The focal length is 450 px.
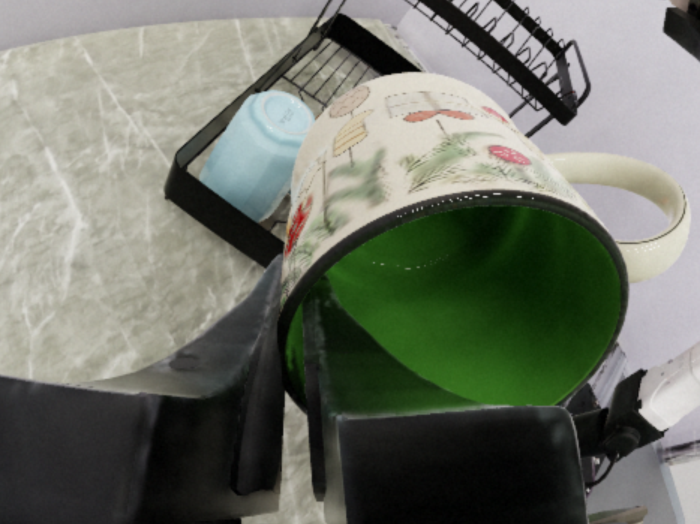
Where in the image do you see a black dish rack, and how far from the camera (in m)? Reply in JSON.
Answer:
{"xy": [341, 29], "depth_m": 0.606}

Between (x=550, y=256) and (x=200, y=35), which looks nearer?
(x=550, y=256)

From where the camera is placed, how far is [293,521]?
34.1 centimetres

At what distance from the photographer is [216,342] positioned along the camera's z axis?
0.269 feet

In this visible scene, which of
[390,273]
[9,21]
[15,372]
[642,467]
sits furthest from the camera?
[642,467]

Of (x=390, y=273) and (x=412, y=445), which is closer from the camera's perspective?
(x=412, y=445)

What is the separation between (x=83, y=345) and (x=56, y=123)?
23.6 cm

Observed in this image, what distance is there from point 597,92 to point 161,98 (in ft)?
2.150

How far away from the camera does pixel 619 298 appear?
4.14 inches

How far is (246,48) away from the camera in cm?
55.7

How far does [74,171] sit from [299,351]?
359 millimetres

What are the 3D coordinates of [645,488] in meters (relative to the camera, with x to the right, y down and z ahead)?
(0.548, 0.416, 0.622)

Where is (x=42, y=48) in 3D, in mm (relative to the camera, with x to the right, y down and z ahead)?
(-359, -252, 394)

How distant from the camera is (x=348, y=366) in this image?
0.248 feet

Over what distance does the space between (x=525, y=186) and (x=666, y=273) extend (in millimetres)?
748

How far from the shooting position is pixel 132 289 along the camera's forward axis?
1.169ft

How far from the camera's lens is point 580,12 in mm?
581

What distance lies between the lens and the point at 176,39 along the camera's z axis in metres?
0.501
